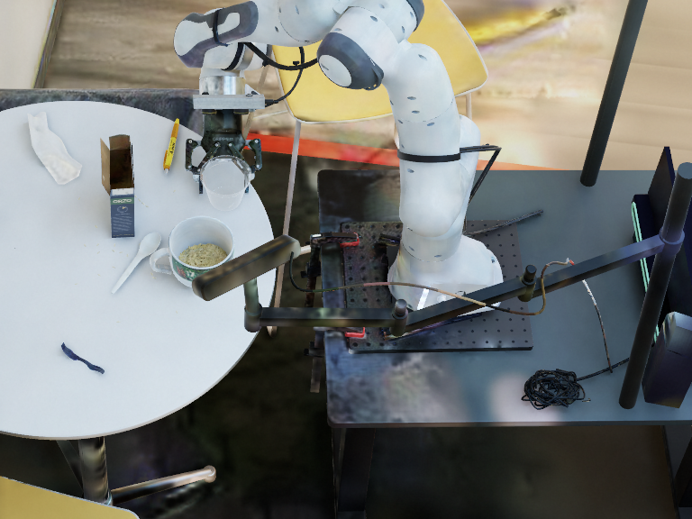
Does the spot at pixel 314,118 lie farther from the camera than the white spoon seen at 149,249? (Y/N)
Y
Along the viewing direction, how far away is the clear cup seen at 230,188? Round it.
11 feet
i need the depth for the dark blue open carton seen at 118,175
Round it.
11 feet
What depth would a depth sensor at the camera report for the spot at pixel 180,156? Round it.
12 feet
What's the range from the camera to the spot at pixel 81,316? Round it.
11 feet
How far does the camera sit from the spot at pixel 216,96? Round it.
11 feet
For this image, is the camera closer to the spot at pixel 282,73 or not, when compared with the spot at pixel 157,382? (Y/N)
N
